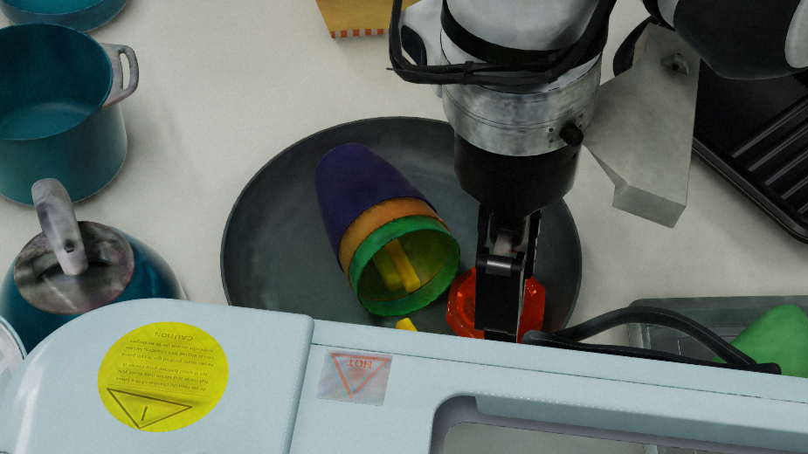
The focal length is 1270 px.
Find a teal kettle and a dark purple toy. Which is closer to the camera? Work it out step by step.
Teal kettle: at (70, 257), depth ≈ 75.4 cm
Dark purple toy: at (344, 175), depth ≈ 87.3 cm
Compare the depths: 75.4 < 87.3
Closer: teal kettle
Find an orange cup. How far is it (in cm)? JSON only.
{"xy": [364, 225], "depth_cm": 83.9}
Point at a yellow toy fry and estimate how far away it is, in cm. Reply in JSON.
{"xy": [395, 282], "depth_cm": 88.2}
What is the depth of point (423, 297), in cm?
89.0
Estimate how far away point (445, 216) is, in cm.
93.5
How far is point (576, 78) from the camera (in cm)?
66.2
